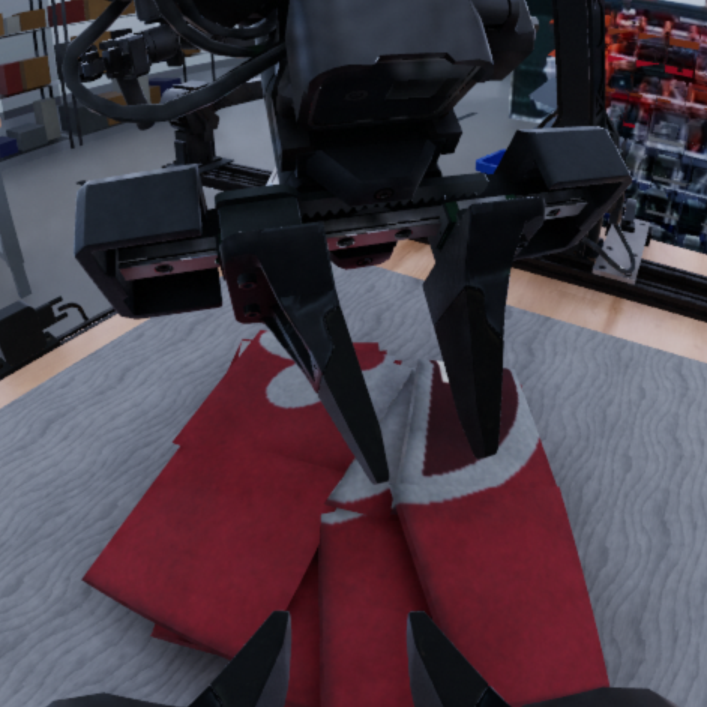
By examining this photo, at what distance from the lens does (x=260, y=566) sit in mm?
182

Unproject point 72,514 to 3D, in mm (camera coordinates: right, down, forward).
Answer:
(-139, 87, 239)

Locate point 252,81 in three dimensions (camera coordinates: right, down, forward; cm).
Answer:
(-17.8, -46.9, 83.5)

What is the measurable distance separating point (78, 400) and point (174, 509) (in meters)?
0.15

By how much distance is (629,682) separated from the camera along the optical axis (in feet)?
0.55

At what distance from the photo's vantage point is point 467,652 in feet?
0.50

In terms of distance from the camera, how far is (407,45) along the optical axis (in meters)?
0.10

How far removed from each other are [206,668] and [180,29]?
23.3 centimetres

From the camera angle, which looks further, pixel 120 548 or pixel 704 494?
pixel 704 494

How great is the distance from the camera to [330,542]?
0.619 feet

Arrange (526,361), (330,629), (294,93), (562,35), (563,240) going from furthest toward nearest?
(562,35) → (526,361) → (563,240) → (330,629) → (294,93)

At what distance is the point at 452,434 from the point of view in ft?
0.74

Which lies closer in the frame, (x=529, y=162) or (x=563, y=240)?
(x=529, y=162)

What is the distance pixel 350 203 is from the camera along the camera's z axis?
0.15m

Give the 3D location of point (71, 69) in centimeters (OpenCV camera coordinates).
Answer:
(-10.0, -9.5, 14.9)

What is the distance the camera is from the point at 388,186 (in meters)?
0.15

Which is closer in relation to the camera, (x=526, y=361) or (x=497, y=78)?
(x=497, y=78)

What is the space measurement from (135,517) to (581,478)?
21.2 cm

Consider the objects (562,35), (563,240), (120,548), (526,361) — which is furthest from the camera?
(562,35)

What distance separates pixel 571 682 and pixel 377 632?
0.221ft

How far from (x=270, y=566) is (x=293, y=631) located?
0.03m

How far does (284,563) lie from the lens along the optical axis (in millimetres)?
182

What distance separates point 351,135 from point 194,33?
0.06m
